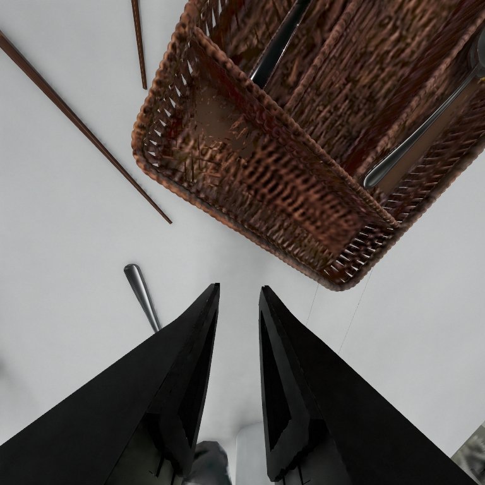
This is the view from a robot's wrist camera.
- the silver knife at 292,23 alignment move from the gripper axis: 39 millimeters to the right, 165 millimeters up.
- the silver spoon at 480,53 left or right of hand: Right.
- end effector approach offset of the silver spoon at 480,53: 142 millimeters.
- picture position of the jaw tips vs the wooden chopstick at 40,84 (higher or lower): Lower.
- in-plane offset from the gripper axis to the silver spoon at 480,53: 212 millimeters to the right, 152 millimeters up.
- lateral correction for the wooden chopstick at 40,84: 159 millimeters to the left.
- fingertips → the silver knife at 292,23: 213 millimeters.
